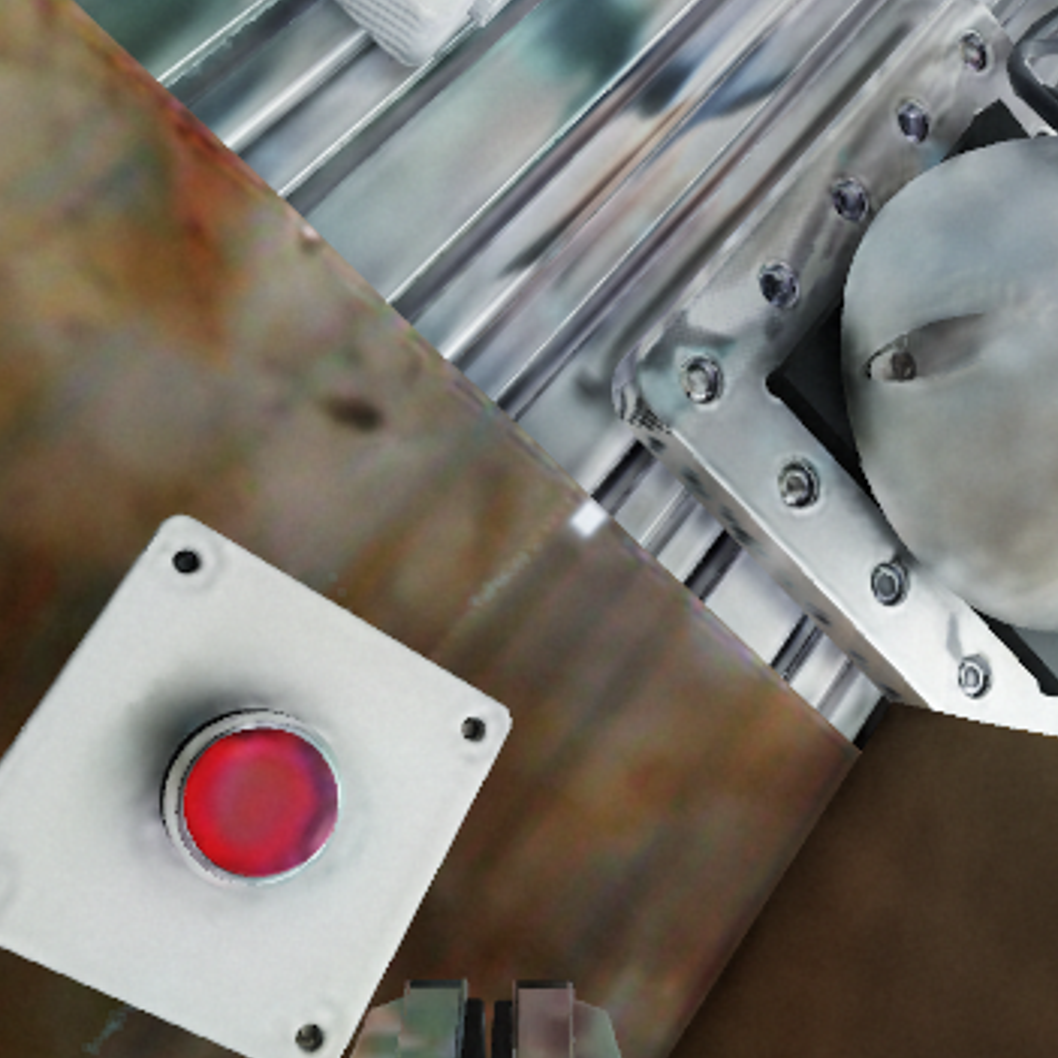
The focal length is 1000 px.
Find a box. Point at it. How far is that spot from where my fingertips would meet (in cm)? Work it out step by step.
Where the fingertips would meet: at (493, 1047), depth ≈ 8.7 cm
Box: at (173, 761), depth ≈ 16.1 cm
Forward = object depth - fingertip depth = 16.1 - 8.7 = 7.4 cm
Right of the fingertips ≈ -5.5 cm
Down from the fingertips ≈ -1.3 cm
Straight-line distance = sqrt(forward^2 + right^2 + down^2) = sqrt(7.4^2 + (-5.5)^2 + (-1.3)^2) = 9.3 cm
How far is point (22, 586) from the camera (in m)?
0.24
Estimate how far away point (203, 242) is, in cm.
26.1
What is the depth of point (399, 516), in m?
0.27
